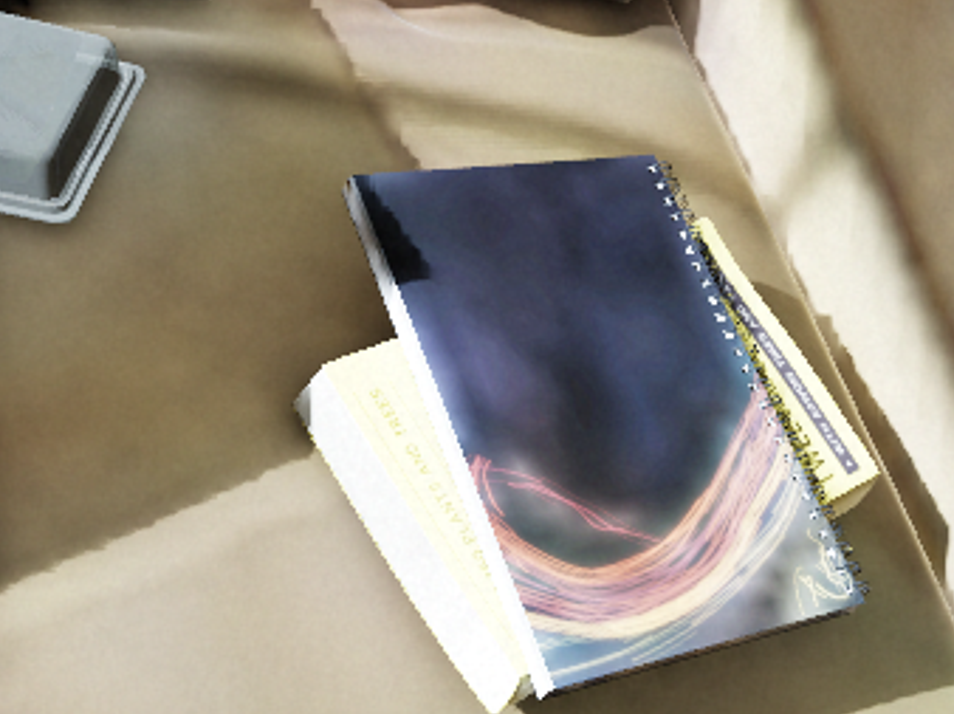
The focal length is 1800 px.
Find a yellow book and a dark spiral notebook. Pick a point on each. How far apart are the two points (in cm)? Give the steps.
Yellow book: at (357, 393), depth ≈ 65.9 cm
Dark spiral notebook: at (596, 325), depth ≈ 71.9 cm
Gap in the image plane ≈ 8.8 cm
Depth gap = 71.9 - 65.9 = 6.0 cm
Straight-line distance = √(gap in the image plane² + depth gap²) = √(8.8² + 6.0²) = 10.7 cm
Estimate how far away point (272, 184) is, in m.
0.753
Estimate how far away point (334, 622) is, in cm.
65.2
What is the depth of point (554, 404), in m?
0.687
